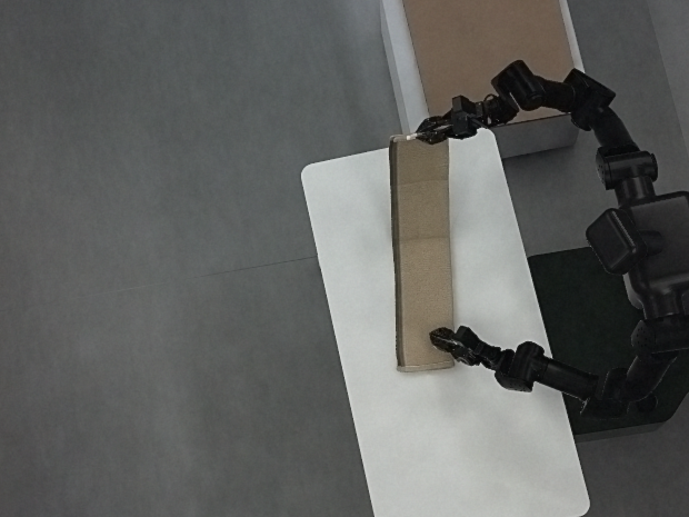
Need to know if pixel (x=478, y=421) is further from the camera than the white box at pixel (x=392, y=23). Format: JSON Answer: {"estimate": false}
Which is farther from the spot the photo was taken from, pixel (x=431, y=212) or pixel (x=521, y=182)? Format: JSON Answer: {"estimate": "pixel (x=521, y=182)"}
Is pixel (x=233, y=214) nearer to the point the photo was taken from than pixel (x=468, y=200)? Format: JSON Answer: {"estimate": false}
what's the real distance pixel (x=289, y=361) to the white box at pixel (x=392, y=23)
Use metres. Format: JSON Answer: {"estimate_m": 1.21}
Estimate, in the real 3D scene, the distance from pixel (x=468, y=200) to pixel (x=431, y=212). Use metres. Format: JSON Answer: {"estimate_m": 0.15}
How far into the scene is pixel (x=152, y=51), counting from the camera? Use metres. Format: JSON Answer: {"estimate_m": 5.41}
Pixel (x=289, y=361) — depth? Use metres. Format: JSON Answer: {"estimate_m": 5.07}
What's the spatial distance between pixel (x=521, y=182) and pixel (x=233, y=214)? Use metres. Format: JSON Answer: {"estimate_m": 1.03}
